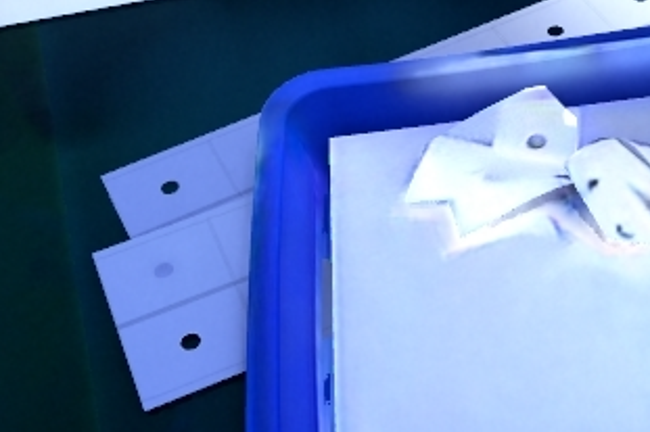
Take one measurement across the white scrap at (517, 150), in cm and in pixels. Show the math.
Actual size: about 8.0 cm
Edge pixels: (415, 202), (576, 121)
Size in the image = sqrt((576 - 415)^2 + (202 - 121)^2) = 180 px
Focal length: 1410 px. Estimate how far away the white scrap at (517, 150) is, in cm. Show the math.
Depth = focal length * actual size / size in the image = 1410 * 8.0 / 180 = 62.7 cm
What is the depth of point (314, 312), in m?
0.55
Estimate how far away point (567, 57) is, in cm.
60.8
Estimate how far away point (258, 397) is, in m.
0.48
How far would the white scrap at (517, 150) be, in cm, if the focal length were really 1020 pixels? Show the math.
Depth = focal length * actual size / size in the image = 1020 * 8.0 / 180 = 45.3 cm
